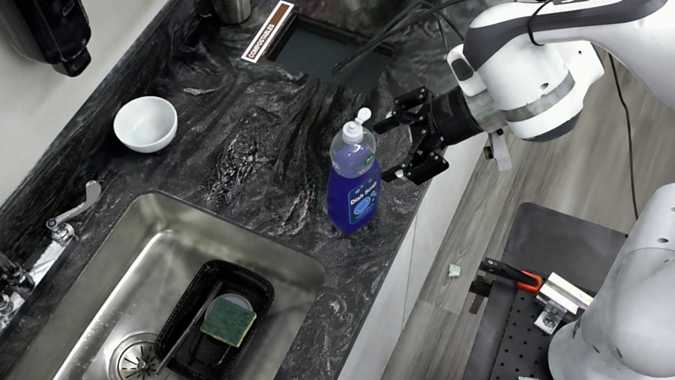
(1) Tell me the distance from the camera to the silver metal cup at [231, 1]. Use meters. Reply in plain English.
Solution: Somewhere near 1.48 m.
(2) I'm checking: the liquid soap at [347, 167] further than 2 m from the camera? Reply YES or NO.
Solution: NO
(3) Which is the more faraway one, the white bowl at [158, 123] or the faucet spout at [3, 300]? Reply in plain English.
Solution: The white bowl is more distant.
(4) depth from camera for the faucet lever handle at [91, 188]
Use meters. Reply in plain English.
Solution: Depth: 1.22 m.
